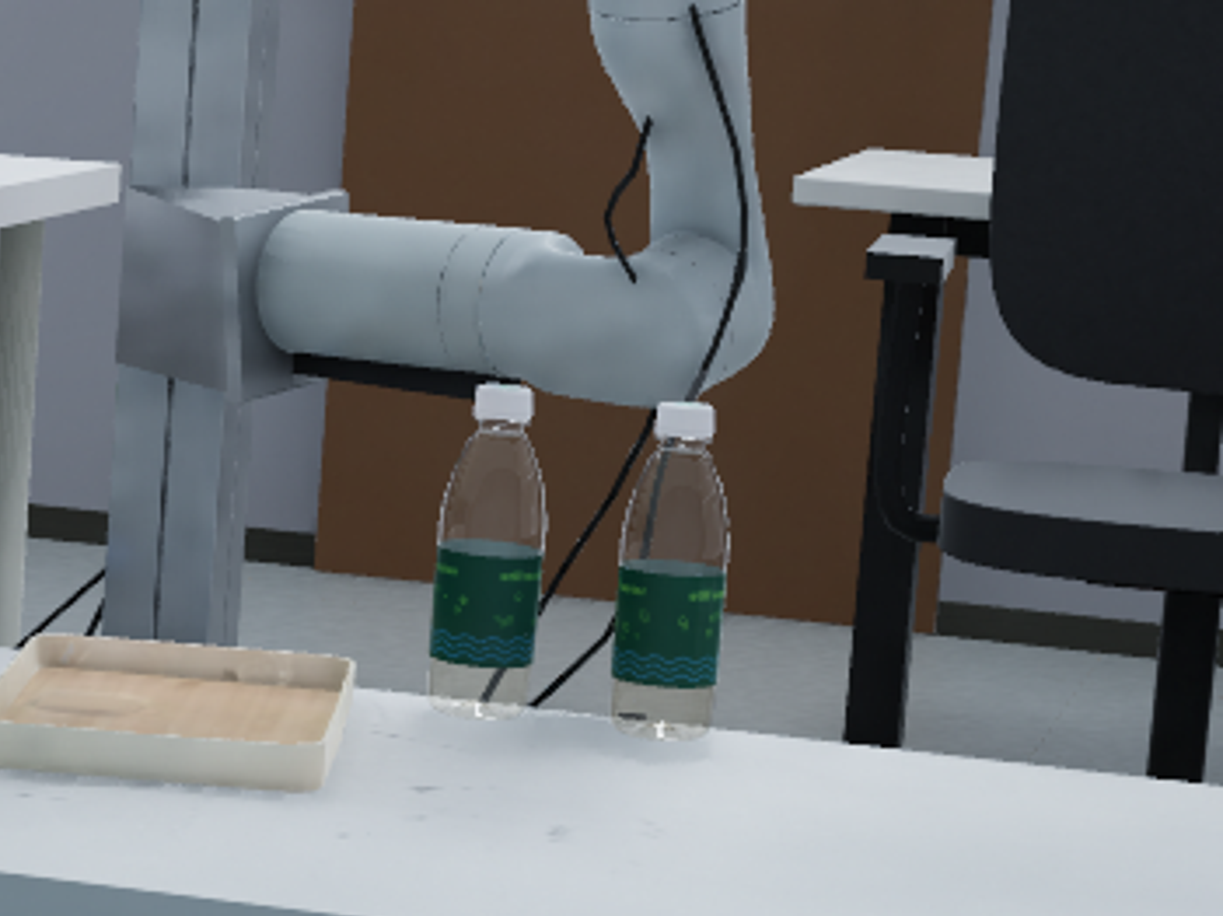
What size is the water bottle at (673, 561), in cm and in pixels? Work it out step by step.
Actual size ≈ 17.0 cm
Edges: (658, 740), (684, 437)
Apparent size = √((684 − 658)² + (740 − 437)²) = 304 px
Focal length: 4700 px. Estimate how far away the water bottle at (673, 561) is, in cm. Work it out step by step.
Depth = focal length × actual size ÷ apparent size = 4700 × 17.0 ÷ 304 = 262.8 cm
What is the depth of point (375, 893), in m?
2.20
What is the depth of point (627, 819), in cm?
241.5
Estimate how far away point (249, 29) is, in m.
3.15
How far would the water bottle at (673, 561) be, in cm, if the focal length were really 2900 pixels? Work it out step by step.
Depth = focal length × actual size ÷ apparent size = 2900 × 17.0 ÷ 304 = 162.2 cm
